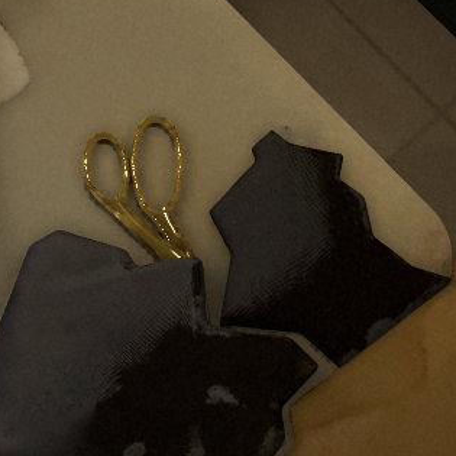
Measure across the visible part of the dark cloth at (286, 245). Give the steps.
True span: about 12.5 cm
Opposite edges: (233, 184), (371, 343)
Span in pixels = sqrt((371 - 233)^2 + (343 - 184)^2) = 211 px
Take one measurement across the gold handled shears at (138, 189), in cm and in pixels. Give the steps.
True span: about 5.2 cm
Opposite edges: (92, 195), (180, 185)
Span in pixels = sqrt((180 - 92)^2 + (195 - 185)^2) = 89 px
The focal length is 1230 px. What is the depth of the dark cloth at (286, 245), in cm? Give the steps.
Depth = focal length * true span / span in pixels = 1230 * 12.5 / 211 = 72.9 cm
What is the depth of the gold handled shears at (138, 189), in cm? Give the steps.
Depth = focal length * true span / span in pixels = 1230 * 5.2 / 89 = 71.9 cm
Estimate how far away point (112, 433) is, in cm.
69.1
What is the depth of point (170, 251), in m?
0.725
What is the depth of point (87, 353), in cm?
70.4
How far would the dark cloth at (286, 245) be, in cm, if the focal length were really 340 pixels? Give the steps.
Depth = focal length * true span / span in pixels = 340 * 12.5 / 211 = 20.1 cm
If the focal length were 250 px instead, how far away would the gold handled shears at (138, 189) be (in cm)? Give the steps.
Depth = focal length * true span / span in pixels = 250 * 5.2 / 89 = 14.6 cm
